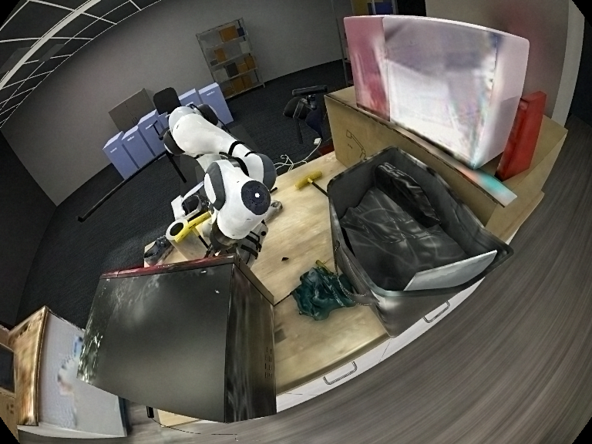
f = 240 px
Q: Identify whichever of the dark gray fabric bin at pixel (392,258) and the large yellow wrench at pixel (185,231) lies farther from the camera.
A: the large yellow wrench
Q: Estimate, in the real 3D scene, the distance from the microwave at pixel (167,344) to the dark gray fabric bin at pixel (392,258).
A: 50.8 centimetres
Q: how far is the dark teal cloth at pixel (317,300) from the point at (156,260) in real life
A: 70.1 centimetres
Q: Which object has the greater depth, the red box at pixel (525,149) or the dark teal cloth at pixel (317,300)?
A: the dark teal cloth
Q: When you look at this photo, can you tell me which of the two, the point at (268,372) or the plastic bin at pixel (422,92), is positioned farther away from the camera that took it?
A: the point at (268,372)
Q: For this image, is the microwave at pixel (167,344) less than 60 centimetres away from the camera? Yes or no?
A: yes
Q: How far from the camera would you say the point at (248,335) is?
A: 45.9 centimetres
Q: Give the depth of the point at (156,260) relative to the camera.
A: 90.0 centimetres
